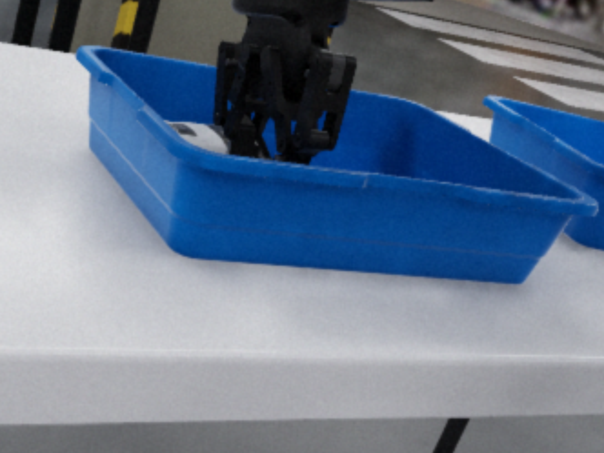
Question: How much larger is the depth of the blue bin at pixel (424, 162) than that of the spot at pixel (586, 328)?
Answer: Looks like 164 mm.

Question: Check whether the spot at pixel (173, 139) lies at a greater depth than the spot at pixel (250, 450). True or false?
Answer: false

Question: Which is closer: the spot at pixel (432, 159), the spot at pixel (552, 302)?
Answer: Pretty sure it's the spot at pixel (552, 302).

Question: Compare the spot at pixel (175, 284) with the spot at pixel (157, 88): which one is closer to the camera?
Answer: It's the spot at pixel (175, 284).

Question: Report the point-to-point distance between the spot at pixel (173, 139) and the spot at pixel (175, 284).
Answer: roughly 82 mm

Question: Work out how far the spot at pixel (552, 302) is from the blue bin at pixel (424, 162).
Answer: Approximately 186 mm.

